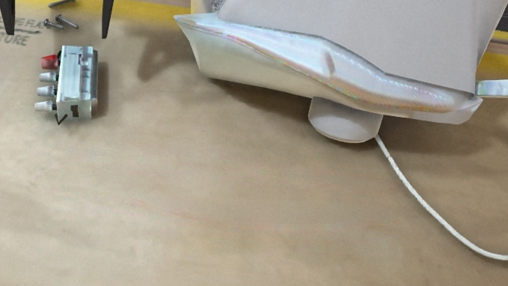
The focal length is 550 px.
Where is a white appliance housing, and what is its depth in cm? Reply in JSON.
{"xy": [361, 71], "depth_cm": 39.1}
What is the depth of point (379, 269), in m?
0.394
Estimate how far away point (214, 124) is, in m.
0.457
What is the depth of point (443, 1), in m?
0.372
